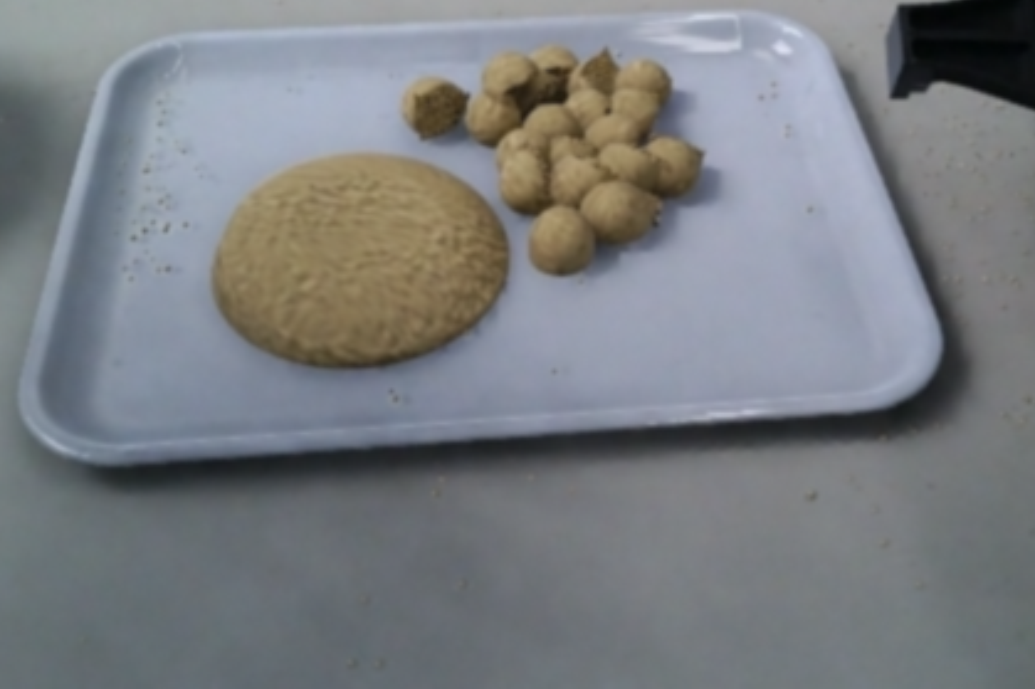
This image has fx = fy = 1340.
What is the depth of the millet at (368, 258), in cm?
40.3
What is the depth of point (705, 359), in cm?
39.0
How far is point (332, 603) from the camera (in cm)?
33.0
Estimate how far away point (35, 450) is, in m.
0.361
